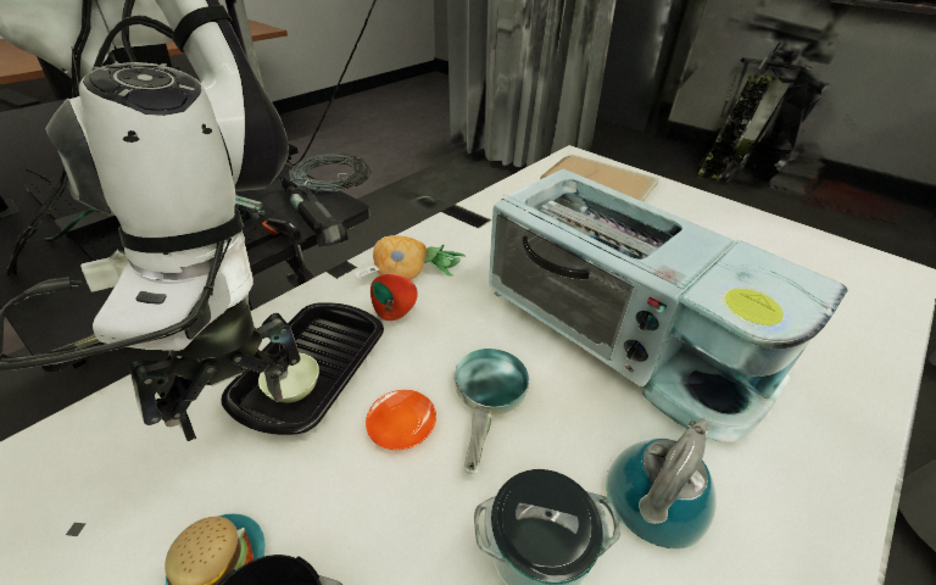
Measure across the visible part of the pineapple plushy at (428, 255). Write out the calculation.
Physical size ≈ 18.0 cm
Opposite edges: (373, 257), (465, 255)
Size in the image = √((465 − 373)² + (257 − 255)²) = 92 px
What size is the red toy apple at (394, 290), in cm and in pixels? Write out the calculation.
Physical size ≈ 7.8 cm
Opposite edges: (394, 274), (394, 320)
Size in the image = 320 − 274 = 46 px
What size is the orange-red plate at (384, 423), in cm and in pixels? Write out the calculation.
Physical size ≈ 9.8 cm
Opposite edges: (365, 419), (436, 419)
Size in the image = 436 − 365 = 71 px
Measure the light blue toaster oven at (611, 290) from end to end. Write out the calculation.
Physical size ≈ 44.1 cm
Opposite edges: (491, 239), (791, 368)
Size in the image = √((791 − 491)² + (368 − 239)²) = 327 px
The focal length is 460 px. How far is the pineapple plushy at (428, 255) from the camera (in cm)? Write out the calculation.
Distance from the camera = focal length × physical size ÷ size in the image = 460 × 18.0 ÷ 92 = 90.0 cm
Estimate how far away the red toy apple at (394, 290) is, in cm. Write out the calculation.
Distance from the camera = focal length × physical size ÷ size in the image = 460 × 7.8 ÷ 46 = 78.0 cm
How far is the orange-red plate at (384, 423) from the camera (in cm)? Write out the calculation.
Distance from the camera = focal length × physical size ÷ size in the image = 460 × 9.8 ÷ 71 = 63.5 cm
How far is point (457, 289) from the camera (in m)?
0.886
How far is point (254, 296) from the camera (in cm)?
200.6
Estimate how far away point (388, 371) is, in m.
0.730
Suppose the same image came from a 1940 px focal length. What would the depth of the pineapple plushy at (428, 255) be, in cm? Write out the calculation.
Distance from the camera = focal length × physical size ÷ size in the image = 1940 × 18.0 ÷ 92 = 379.6 cm
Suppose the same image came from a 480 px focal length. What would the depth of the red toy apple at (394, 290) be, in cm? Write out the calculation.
Distance from the camera = focal length × physical size ÷ size in the image = 480 × 7.8 ÷ 46 = 81.4 cm
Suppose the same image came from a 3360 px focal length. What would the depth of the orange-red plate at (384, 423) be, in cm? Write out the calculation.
Distance from the camera = focal length × physical size ÷ size in the image = 3360 × 9.8 ÷ 71 = 463.8 cm
